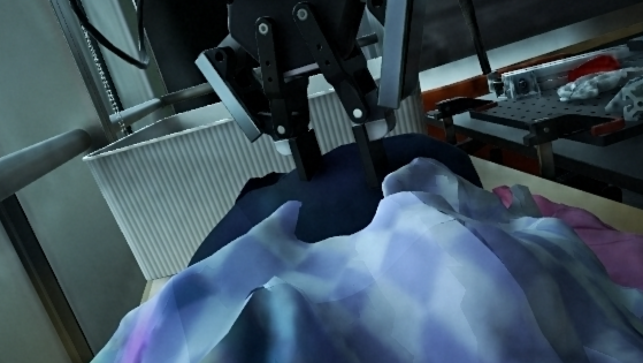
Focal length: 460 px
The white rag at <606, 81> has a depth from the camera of 64.8 centimetres.
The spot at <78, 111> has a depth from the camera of 71.9 centimetres.
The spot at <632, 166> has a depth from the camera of 43.9 centimetres.
